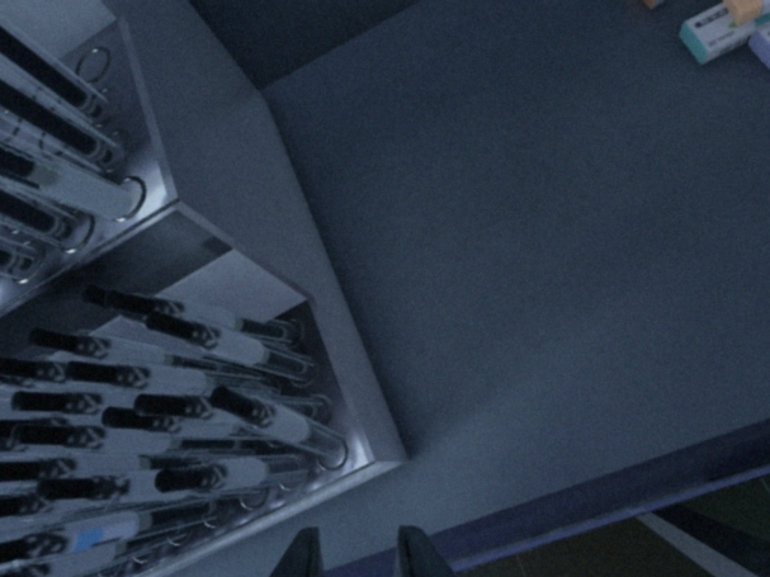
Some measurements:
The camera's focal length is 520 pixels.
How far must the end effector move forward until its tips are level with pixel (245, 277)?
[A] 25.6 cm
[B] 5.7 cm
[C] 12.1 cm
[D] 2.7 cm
[C]
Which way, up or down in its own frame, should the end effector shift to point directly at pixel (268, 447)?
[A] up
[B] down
[B]
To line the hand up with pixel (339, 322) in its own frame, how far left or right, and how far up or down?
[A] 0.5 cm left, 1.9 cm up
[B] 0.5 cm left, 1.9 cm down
[B]
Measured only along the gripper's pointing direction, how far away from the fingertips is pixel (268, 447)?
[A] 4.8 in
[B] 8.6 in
[A]
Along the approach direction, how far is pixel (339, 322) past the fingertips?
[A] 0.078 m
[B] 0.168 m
[B]
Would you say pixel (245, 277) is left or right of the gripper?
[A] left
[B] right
[A]
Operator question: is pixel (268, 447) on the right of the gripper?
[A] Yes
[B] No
[B]
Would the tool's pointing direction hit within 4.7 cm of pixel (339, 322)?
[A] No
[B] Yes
[B]
